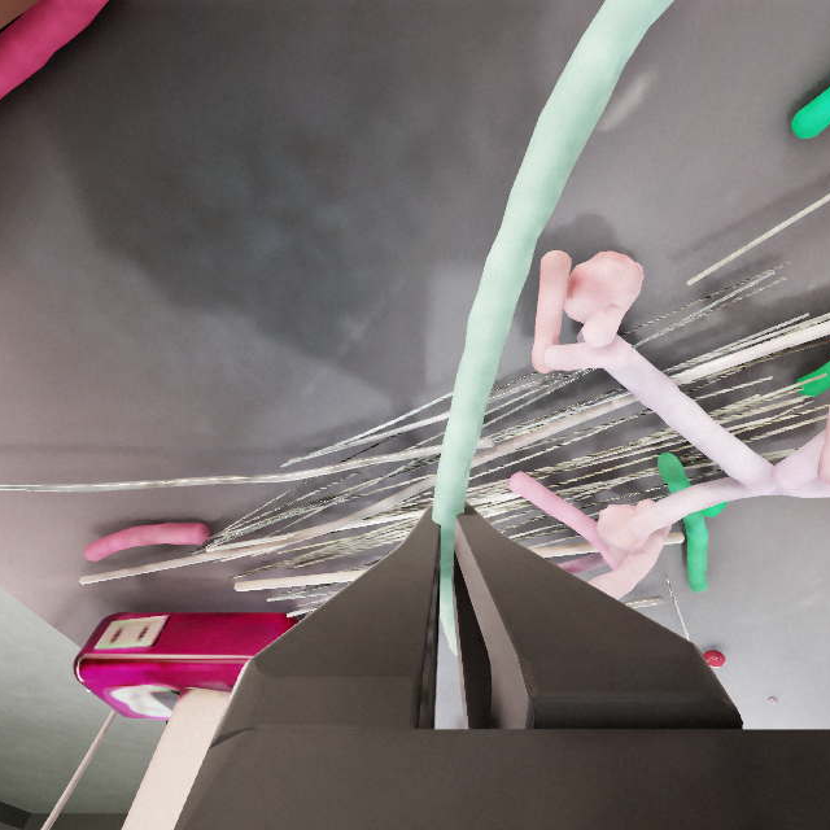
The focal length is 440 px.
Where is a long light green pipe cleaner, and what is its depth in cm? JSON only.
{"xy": [597, 69], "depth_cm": 5.7}
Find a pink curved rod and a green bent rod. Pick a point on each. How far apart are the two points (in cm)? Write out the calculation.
Pink curved rod: at (183, 533), depth ≈ 18.3 cm
Green bent rod: at (695, 536), depth ≈ 16.7 cm
Offset in the image plane ≈ 20.4 cm
Depth offset = 18.3 - 16.7 = 1.6 cm
Total distance = √(offset in the image plane² + depth offset²) = √(20.4² + 1.6²) = 20.5 cm
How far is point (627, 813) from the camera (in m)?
0.035
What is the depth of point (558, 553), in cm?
17.6
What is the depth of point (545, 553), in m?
0.177
